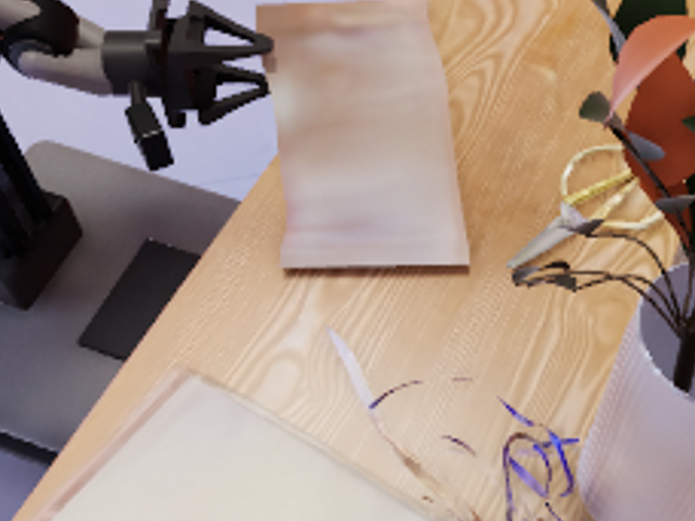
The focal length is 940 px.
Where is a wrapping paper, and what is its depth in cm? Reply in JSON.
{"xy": [345, 132], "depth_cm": 80.6}
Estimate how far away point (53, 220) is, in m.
1.332
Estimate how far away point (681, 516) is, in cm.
57.8
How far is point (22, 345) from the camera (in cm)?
131.8
